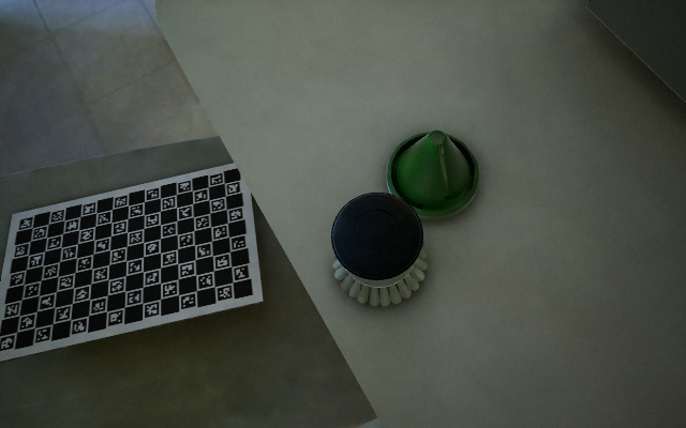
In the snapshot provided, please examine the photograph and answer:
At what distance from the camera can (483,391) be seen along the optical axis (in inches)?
16.27

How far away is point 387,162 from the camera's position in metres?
0.475

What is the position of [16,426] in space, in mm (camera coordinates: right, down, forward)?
(-368, 240, 684)

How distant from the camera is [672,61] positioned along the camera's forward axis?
42.9cm

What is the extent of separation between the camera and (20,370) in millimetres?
709

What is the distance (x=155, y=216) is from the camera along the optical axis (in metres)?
0.720

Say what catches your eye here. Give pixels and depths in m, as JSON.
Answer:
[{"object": "checkered board", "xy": [55, 304], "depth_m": 0.669}, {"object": "green cone", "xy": [424, 177], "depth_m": 0.427}]

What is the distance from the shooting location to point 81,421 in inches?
26.71

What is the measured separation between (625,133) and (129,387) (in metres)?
0.579

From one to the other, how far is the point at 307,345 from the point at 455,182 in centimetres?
33.3

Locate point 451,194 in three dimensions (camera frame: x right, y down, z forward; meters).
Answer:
(0.080, -0.015, 0.445)

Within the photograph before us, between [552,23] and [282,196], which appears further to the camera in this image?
[552,23]

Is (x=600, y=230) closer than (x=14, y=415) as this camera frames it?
Yes

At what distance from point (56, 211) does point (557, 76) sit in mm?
597

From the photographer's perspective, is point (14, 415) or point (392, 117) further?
point (14, 415)

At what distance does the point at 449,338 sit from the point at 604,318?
0.354ft

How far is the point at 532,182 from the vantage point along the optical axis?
1.508 feet

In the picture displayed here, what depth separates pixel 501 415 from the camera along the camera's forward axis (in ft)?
1.336
